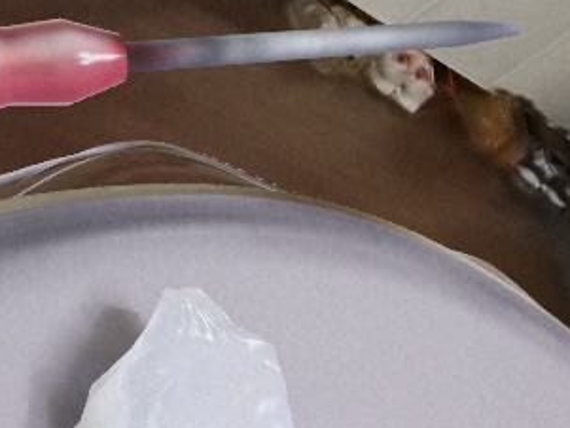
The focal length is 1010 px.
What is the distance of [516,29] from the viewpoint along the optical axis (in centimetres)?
23.6

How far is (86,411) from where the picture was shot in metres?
0.305

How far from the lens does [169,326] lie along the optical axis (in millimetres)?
314

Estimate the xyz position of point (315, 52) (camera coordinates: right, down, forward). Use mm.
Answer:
(6, -34, 212)

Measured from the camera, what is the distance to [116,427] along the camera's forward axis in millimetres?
290

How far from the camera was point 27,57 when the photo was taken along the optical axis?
18.1 cm

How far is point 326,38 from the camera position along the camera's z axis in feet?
0.698

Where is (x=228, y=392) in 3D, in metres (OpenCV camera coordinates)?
(-0.018, 0.055, 0.309)

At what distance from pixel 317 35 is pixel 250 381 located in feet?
0.459

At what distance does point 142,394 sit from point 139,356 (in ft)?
0.060

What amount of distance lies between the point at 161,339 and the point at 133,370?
1.5 cm

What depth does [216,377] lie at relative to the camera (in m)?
0.309

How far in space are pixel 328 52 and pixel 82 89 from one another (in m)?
0.055

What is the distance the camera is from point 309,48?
0.693ft

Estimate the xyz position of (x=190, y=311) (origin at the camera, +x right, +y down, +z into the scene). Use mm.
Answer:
(-31, 32, 328)

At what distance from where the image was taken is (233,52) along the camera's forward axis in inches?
8.02
